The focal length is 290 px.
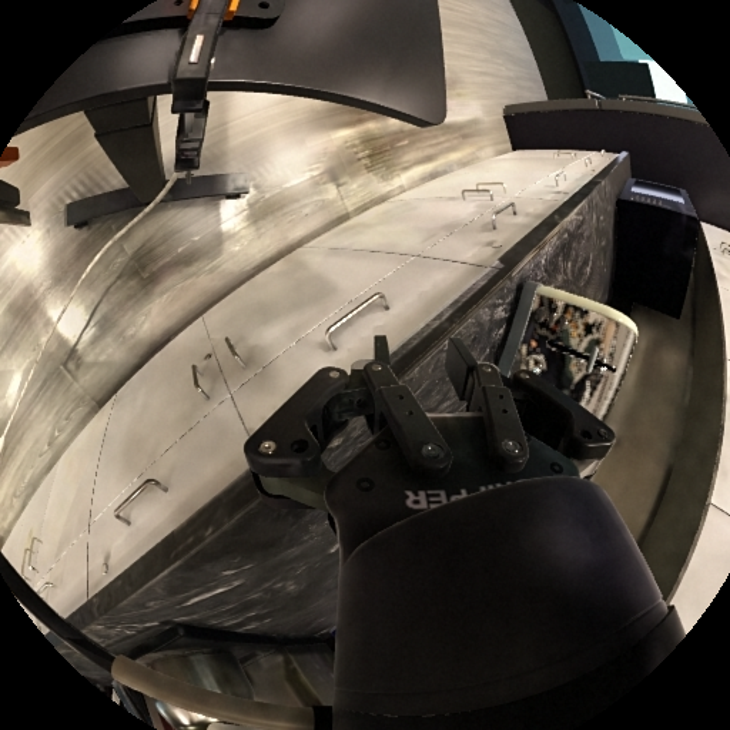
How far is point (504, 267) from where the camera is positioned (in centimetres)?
34.4

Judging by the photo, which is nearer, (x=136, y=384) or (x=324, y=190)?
(x=136, y=384)

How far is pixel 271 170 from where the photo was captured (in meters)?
0.800

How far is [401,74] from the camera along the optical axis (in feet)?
0.456

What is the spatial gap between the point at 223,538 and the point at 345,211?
110.9 centimetres

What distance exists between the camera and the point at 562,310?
0.980 ft

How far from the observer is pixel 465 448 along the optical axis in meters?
0.087

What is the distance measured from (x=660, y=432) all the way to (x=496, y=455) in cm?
99.4

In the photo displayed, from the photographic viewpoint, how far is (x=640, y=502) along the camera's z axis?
0.453 m

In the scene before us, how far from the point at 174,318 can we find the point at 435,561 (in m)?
1.021

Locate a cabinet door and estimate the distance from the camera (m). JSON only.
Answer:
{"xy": [332, 283], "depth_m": 0.553}

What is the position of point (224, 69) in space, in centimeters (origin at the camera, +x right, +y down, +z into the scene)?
(-7.8, -16.4, 8.5)

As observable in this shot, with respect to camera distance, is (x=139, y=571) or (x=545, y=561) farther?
(x=139, y=571)

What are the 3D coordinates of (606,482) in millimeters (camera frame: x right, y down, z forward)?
(657, 320, 547)

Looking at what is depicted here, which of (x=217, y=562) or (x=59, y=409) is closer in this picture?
(x=217, y=562)

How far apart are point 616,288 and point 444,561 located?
1363mm

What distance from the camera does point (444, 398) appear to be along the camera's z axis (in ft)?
1.086

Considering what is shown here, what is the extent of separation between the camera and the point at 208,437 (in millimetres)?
344
